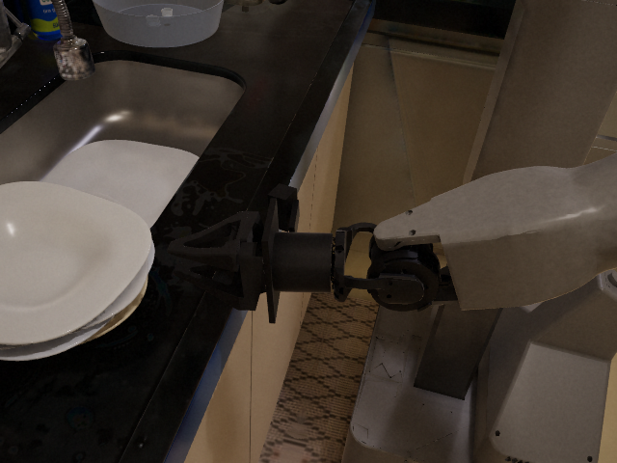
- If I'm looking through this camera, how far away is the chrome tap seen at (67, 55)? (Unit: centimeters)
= 82.3
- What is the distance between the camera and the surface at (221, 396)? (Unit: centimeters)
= 82.3
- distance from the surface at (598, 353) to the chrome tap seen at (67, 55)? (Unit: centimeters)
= 112.4
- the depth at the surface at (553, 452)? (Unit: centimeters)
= 117.8
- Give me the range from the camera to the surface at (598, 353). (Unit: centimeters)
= 121.4
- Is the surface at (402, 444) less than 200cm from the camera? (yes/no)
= yes
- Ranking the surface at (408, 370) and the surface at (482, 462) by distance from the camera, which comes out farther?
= surface at (408, 370)
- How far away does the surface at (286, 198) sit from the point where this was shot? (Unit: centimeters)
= 61.3
